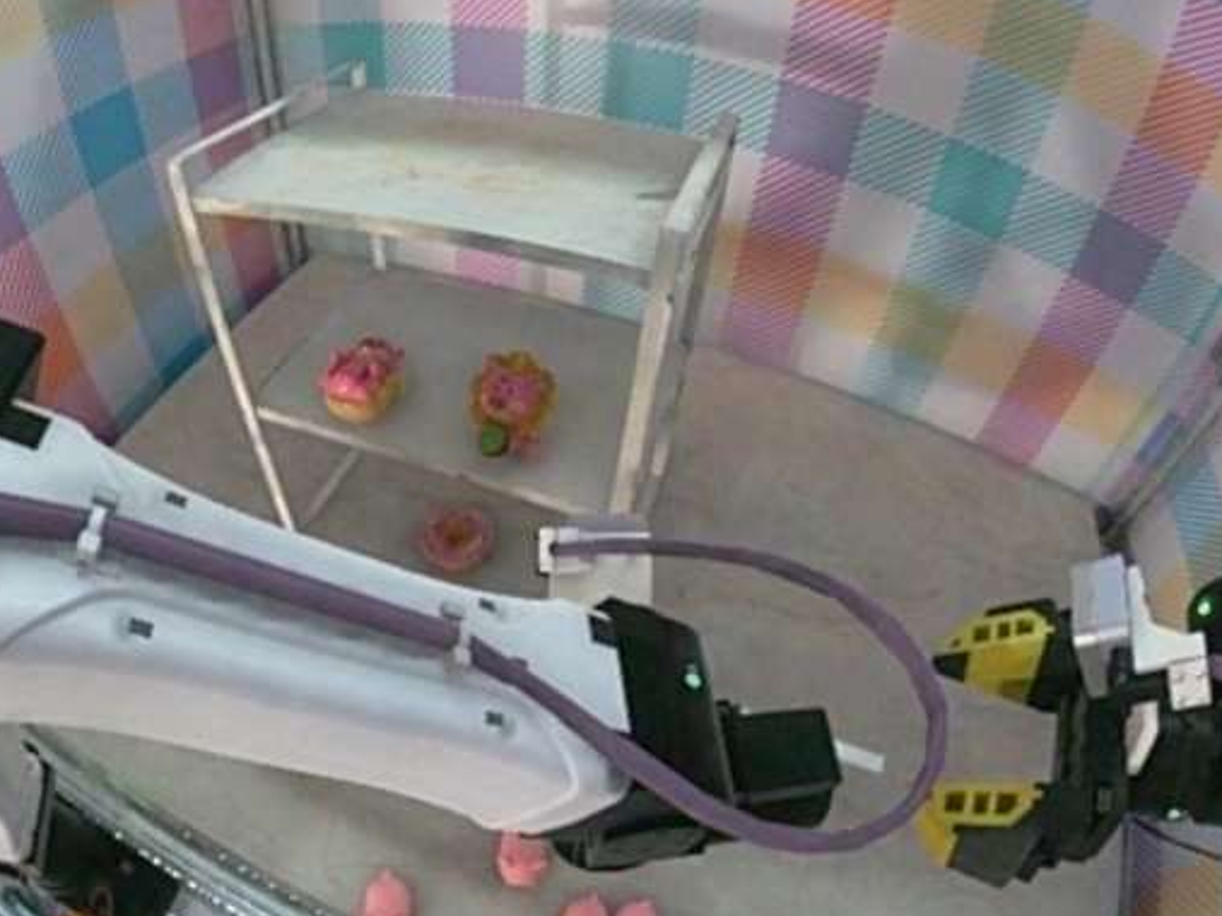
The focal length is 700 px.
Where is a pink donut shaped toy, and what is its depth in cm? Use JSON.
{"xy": [444, 543], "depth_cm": 59.3}
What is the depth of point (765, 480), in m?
0.665
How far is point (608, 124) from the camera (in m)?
0.401
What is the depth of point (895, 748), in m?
0.504
